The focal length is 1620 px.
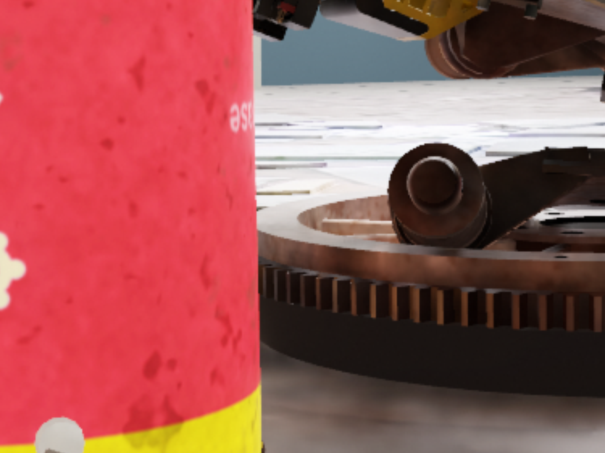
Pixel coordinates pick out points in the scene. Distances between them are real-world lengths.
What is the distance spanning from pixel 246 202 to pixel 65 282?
0.070 m

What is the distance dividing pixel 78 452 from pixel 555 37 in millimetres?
366

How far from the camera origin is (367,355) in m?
0.601

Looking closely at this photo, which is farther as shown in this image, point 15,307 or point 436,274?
point 436,274

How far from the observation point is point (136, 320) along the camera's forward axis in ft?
1.395

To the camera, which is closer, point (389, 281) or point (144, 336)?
point (144, 336)

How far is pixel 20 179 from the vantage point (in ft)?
1.339

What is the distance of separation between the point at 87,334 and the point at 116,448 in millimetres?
32

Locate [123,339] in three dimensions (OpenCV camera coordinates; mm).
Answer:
(-47, 30, 423)

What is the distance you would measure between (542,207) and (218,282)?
8.27 inches

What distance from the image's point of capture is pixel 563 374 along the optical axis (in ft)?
1.855

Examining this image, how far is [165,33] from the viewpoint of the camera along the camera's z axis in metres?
0.424

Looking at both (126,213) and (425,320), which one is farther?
(425,320)

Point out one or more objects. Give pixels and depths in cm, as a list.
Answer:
- red can (60, 376): 41.7 cm

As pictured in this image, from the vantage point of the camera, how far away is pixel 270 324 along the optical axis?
650 mm

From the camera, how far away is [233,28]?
45.0cm

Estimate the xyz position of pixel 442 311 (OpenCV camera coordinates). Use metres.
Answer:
(0.049, 0.030, 0.570)

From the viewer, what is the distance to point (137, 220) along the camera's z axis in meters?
0.423
